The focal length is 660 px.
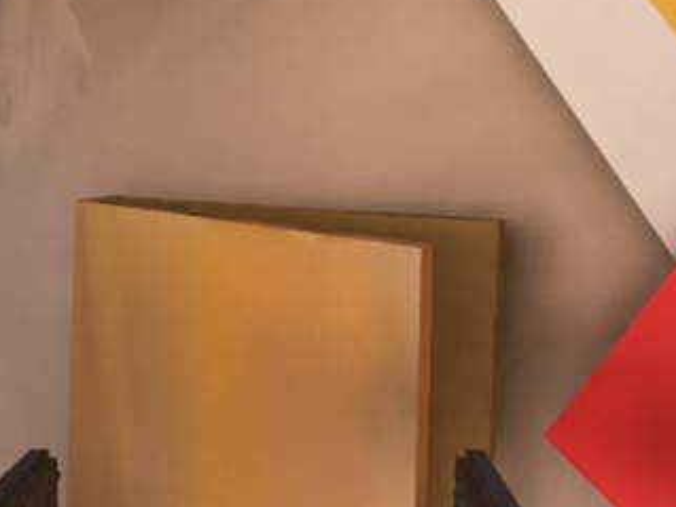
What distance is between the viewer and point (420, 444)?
0.18 meters

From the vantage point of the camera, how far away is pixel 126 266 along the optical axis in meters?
0.28

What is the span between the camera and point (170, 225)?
0.25m

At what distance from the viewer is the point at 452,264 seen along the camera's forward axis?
215 millimetres

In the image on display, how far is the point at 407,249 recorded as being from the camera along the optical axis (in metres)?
0.17
